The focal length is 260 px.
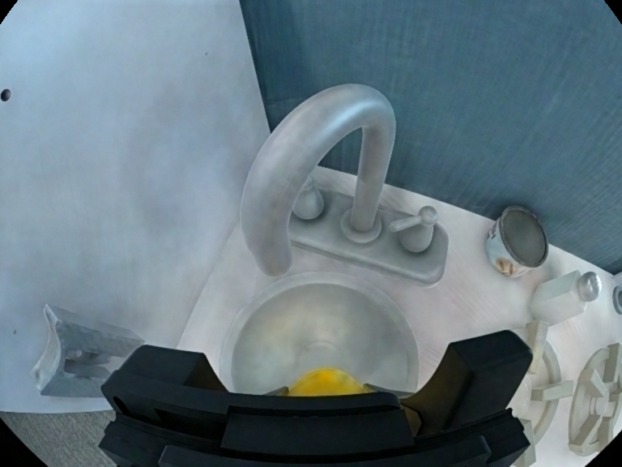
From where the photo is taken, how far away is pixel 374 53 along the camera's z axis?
142mm

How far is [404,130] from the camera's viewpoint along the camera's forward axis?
0.192m

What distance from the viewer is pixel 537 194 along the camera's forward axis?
0.171 metres

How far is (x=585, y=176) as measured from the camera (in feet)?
0.406

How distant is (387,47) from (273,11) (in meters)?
0.085

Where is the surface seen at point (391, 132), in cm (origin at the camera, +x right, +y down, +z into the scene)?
(3.9, -4.9, 11.5)

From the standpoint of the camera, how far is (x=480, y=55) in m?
0.109

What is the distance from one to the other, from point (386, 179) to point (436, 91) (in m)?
0.115

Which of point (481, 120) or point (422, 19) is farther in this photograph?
point (481, 120)

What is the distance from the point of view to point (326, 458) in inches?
1.07

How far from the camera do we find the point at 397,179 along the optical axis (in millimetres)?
246

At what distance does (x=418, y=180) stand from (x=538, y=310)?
0.175 metres

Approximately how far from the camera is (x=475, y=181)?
0.200m

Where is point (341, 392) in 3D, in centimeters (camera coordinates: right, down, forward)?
(1.7, 8.7, 12.2)

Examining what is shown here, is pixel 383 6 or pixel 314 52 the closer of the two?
pixel 383 6

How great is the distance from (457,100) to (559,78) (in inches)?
3.11
